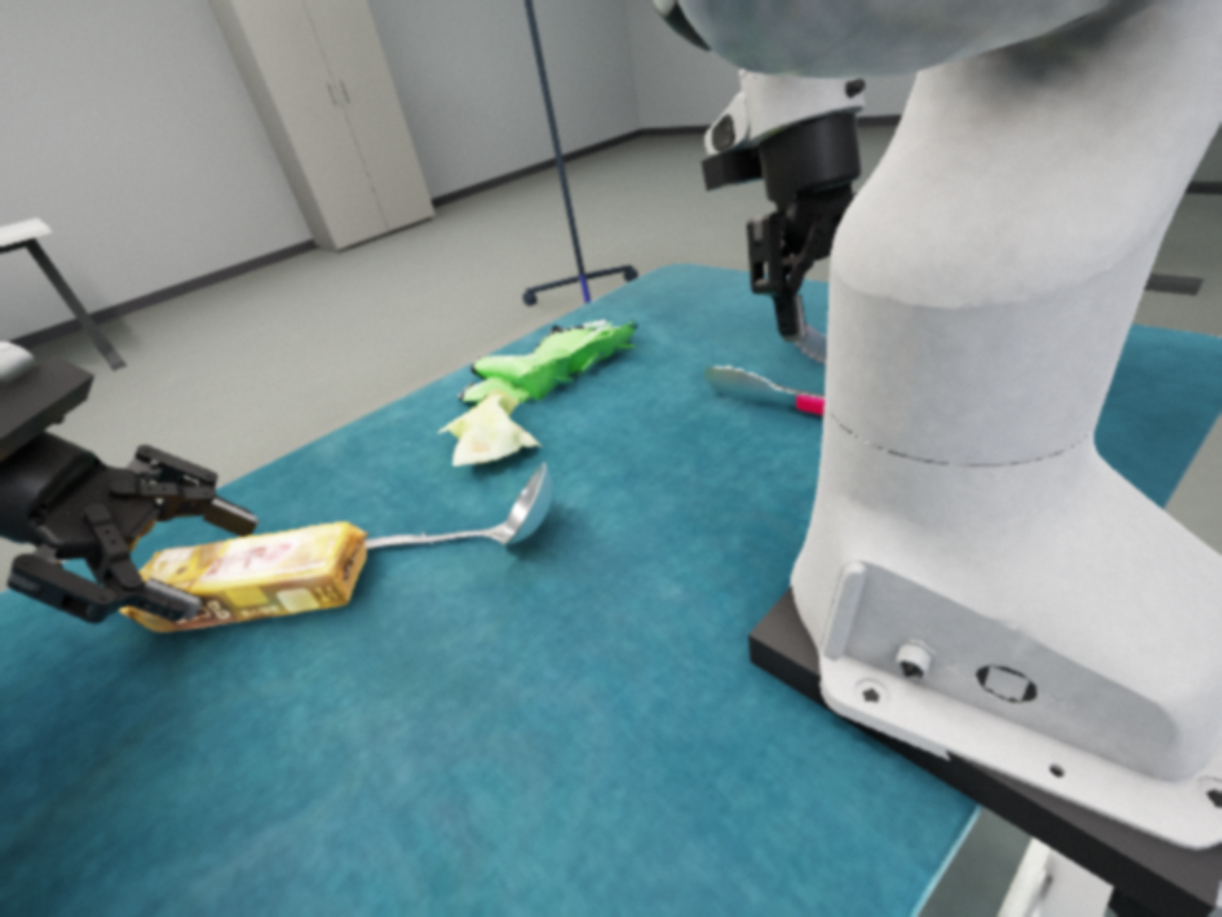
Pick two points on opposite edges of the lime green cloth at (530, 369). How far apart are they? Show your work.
Physical size ≈ 24.1 cm
Edges: (458, 401), (637, 323)
Size in pixels = √((637 − 458)² + (401 − 323)²) = 195 px
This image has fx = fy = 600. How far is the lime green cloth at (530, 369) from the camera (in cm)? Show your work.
Distance from the camera = focal length × physical size ÷ size in pixels = 600 × 24.1 ÷ 195 = 74.2 cm
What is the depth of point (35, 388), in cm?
39.0
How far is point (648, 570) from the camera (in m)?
0.44
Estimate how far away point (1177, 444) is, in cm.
45.8
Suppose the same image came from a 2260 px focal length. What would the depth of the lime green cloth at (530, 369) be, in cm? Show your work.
Distance from the camera = focal length × physical size ÷ size in pixels = 2260 × 24.1 ÷ 195 = 279.3 cm
